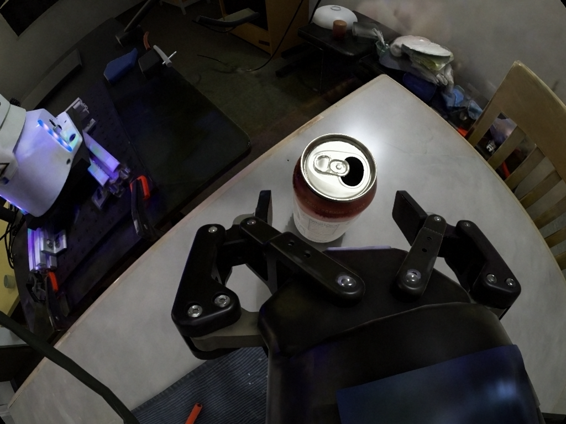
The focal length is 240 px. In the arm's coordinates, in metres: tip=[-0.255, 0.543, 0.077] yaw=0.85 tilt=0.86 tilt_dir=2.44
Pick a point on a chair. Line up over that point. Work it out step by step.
Chair: pixel (521, 90)
Where the gripper would land: (319, 229)
Gap right in the image ≈ 0.369 m
Gap up in the image ≈ 0.200 m
Image right, in the arm's axes = (cos(yaw), sin(yaw)) = (cos(0.85), sin(0.85)) = (0.660, 0.751)
Image up, in the arm's axes = (-sin(yaw), cos(yaw)) = (-0.751, 0.660)
Move = gap right × image right + gap up × image up = 0.369 × (0.660, 0.751) + 0.200 × (-0.751, 0.660) = (0.093, 0.409) m
Target = tip + move = (-0.255, 0.543) + (0.093, 0.409) = (-0.162, 0.952) m
Distance to move = √(0.093² + 0.409²) = 0.419 m
Lined up before moving (within 0.02 m)? 0.419 ≥ 0.02, so no
